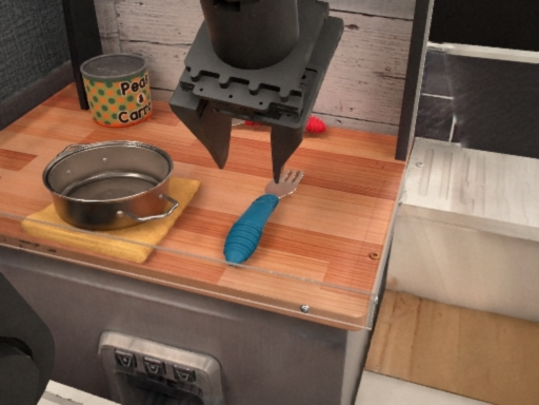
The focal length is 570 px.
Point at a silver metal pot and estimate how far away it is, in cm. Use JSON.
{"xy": [100, 176], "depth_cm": 50.7}
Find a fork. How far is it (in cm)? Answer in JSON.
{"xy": [257, 218], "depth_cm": 44.0}
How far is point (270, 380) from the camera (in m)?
0.48
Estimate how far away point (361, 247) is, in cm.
44.1
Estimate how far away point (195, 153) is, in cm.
56.2
